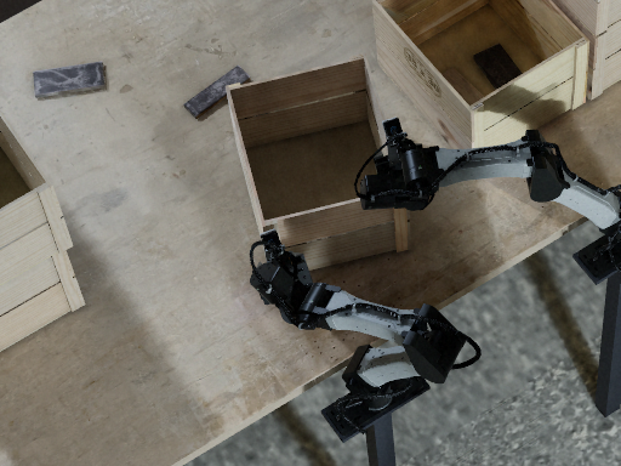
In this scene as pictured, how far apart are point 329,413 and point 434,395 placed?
934 mm

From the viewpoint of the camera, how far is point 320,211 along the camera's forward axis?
413.6 centimetres

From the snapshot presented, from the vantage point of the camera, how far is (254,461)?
4994 millimetres

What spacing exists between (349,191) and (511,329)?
0.866m

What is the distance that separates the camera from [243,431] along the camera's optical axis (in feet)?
16.521

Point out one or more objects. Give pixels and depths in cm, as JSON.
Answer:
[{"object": "narrow dark block", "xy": [229, 78], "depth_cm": 457.4}]

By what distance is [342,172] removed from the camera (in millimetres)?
4436

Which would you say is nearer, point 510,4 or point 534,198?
point 534,198

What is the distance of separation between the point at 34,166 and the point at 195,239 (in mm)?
526

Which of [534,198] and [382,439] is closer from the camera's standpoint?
[534,198]

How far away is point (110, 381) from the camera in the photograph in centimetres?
422.9

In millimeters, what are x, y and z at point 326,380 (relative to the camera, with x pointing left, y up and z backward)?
(-40, -359, -5082)

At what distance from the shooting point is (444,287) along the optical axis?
428.4cm

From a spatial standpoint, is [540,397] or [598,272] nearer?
[598,272]

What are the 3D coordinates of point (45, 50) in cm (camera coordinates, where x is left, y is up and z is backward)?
(59.3, 40.8, -466.3)

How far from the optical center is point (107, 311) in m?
4.312

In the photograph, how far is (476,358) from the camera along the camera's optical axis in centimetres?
382.4

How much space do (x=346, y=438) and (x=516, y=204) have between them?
640mm
